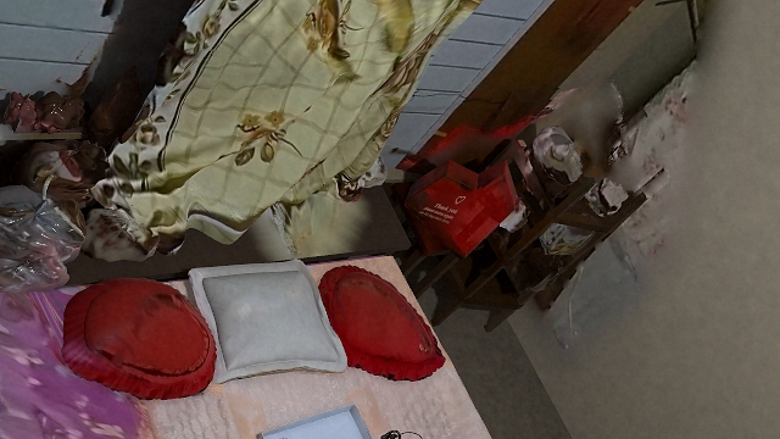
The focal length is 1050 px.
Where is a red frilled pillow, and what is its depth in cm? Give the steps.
Position in the image: (123, 340)
Endpoints: (63, 333), (215, 343)
Apparent size = √((215 − 63)² + (343 − 333)²) = 152 px
Real size ≈ 41.1 cm
Distance = focal length × real size ÷ apparent size = 1050 × 41.1 ÷ 152 = 283.9 cm
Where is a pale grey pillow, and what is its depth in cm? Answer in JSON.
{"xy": [258, 323], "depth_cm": 302.9}
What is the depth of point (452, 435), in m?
3.33
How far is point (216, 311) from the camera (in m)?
3.03
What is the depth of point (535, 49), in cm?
367.0
